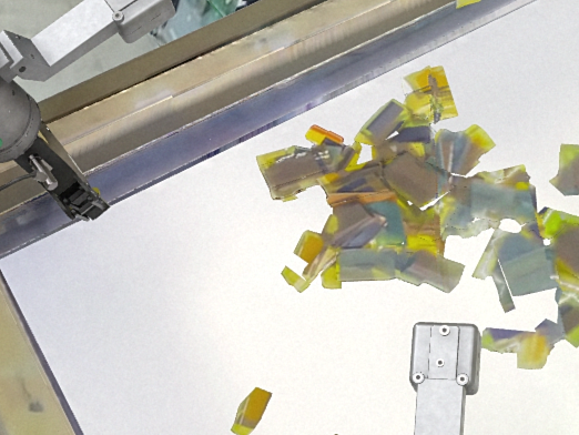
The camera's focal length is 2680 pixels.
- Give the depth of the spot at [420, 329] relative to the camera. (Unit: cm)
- roughly 173 centimeters
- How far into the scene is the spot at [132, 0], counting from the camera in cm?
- roughly 190 centimeters
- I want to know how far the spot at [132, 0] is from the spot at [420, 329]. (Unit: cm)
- roughly 34 centimeters
